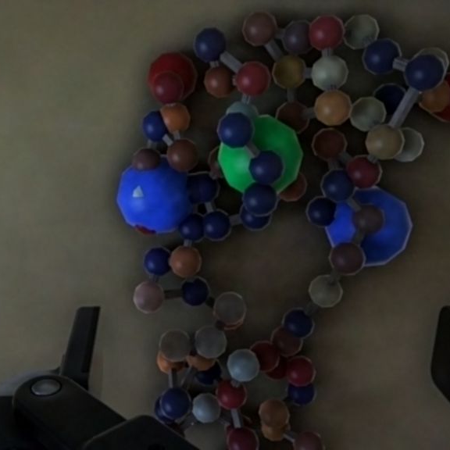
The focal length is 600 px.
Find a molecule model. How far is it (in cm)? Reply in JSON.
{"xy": [269, 164], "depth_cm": 14.1}
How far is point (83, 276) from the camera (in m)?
0.178
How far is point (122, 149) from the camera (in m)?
0.168
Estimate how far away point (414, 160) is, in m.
0.169
